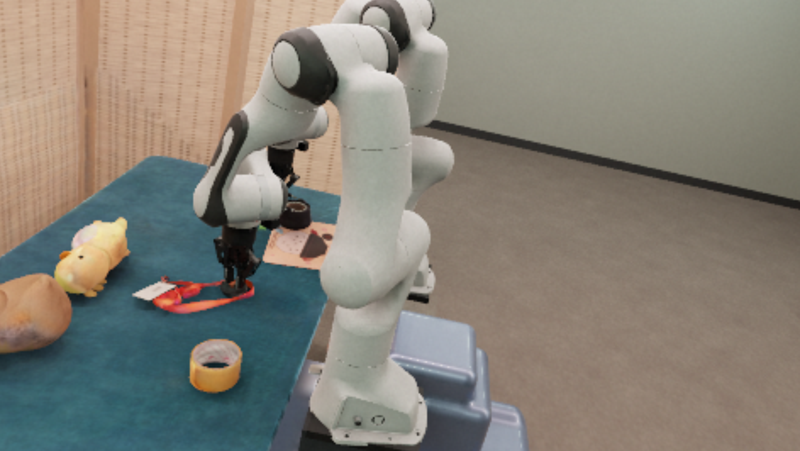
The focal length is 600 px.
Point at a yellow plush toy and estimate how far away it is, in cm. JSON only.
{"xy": [90, 270], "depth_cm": 124.9}
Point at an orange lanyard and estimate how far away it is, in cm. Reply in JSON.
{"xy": [165, 300], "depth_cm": 128.9}
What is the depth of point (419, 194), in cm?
145.9
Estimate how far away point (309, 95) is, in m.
0.891
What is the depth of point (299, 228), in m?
1.680
